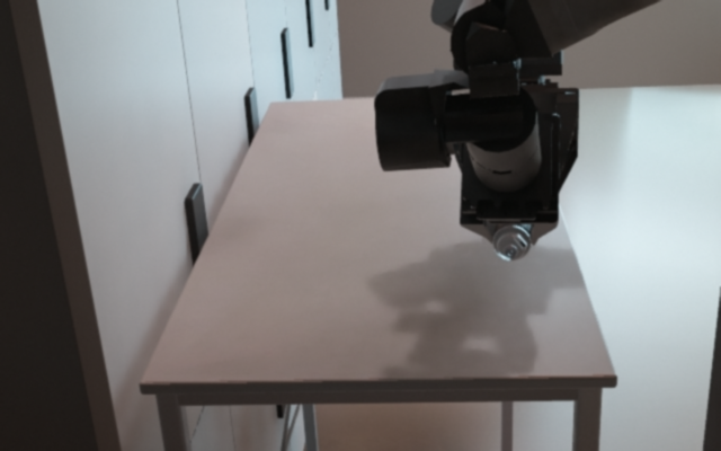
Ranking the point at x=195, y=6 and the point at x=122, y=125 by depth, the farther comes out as the point at x=195, y=6.
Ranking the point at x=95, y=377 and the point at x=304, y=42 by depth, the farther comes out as the point at x=304, y=42.
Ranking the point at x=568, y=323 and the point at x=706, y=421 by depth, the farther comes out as the point at x=706, y=421.
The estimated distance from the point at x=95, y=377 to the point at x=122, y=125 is 217 mm.
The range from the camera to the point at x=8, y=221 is 743 mm.
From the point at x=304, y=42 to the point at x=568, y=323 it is 1362 mm.
